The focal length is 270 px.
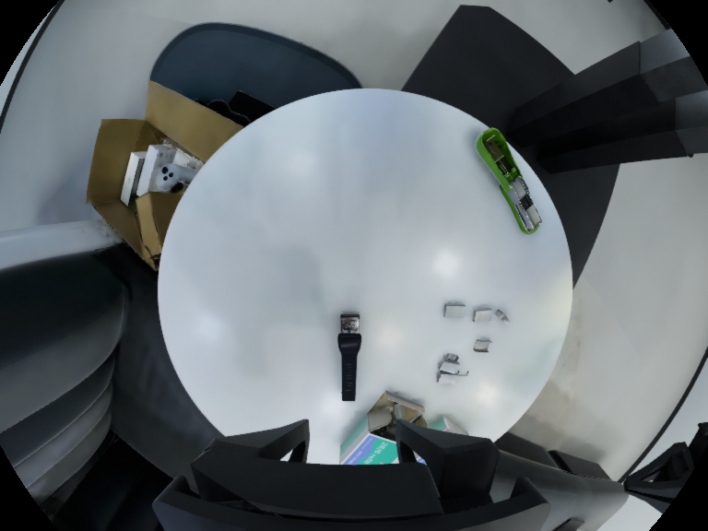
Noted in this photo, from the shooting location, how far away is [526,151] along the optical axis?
47.6 cm

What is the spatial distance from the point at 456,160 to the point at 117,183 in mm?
719

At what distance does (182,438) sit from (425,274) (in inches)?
22.00

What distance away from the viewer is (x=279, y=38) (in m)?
0.636

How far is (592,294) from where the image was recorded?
0.798 m

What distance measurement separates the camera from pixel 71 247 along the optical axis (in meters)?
0.328

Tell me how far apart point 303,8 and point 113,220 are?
0.879 metres

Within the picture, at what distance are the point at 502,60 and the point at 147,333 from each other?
0.919 meters

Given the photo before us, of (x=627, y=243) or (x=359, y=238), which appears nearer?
(x=359, y=238)

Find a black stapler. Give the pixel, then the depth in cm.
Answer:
(348, 345), 21.9 cm

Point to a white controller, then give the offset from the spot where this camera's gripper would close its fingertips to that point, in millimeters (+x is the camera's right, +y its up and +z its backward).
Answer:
[165,175], offset (-422, 295, -353)

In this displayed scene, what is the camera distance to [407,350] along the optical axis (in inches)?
10.36

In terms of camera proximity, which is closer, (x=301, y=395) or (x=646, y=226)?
(x=301, y=395)

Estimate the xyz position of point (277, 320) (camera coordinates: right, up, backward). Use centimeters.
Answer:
(-7.5, -5.4, -25.7)

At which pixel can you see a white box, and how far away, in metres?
(133,167), 0.459 metres

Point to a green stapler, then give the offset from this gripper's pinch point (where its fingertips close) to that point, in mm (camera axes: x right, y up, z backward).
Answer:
[514,182], offset (151, 172, -80)

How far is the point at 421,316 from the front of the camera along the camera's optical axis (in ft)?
0.842

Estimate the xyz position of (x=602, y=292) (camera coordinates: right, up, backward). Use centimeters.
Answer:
(102.7, -11.2, -79.7)

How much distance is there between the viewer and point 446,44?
0.433 m

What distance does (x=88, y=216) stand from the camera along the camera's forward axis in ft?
2.476

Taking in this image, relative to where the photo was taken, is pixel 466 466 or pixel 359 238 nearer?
pixel 466 466
